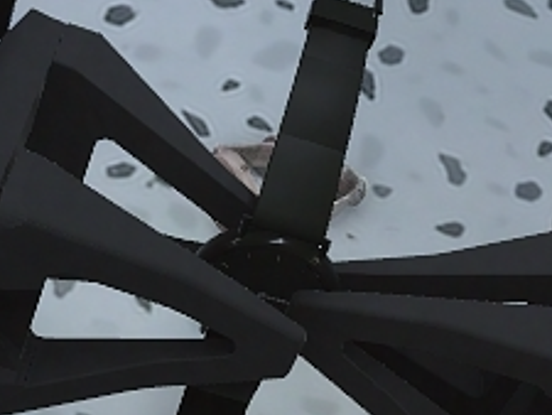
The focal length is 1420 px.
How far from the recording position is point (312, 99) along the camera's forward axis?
12.86 inches

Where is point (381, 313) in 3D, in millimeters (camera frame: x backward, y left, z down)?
(-323, -24, 24)

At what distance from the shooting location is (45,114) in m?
0.329

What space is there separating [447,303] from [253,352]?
4.6 centimetres

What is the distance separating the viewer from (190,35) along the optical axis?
0.692m

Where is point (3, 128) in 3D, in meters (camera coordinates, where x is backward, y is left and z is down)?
(-0.298, 0.057, -0.016)

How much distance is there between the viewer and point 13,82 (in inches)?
12.29

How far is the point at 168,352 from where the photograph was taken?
32.3 cm

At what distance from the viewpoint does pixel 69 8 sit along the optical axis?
0.679 m

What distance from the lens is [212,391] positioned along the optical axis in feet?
1.184

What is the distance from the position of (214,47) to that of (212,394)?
354mm

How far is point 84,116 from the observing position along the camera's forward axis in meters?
0.328
